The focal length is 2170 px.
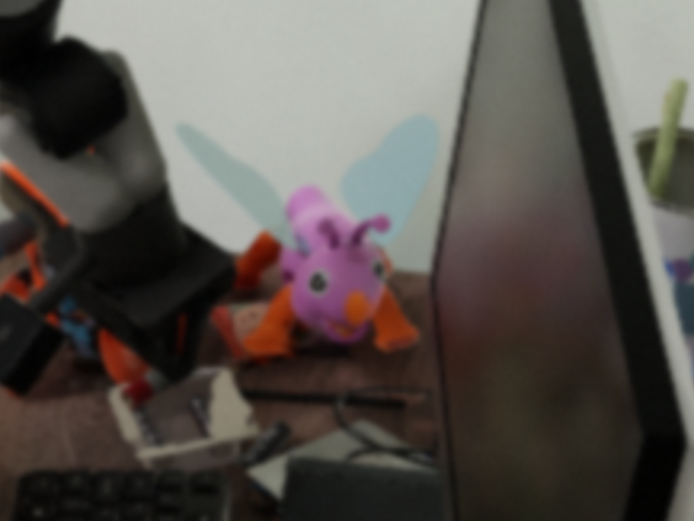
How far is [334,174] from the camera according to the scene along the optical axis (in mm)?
1910

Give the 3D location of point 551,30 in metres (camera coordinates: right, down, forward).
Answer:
(0.084, -0.094, 0.882)

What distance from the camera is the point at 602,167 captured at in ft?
2.595

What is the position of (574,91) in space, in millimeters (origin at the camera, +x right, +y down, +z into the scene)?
(88, -65, 835)

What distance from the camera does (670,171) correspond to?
1.446 meters

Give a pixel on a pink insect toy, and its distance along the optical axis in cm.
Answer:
[321, 244], 143.1 cm

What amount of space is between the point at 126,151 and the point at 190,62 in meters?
0.840

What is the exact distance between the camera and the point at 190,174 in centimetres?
207.4

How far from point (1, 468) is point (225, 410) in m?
0.142

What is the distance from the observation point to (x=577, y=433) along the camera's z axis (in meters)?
0.773

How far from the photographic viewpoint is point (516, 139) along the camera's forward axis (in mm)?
957

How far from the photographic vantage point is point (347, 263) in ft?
4.598

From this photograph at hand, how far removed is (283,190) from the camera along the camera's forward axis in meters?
1.974

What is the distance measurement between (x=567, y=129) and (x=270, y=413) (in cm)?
62.9
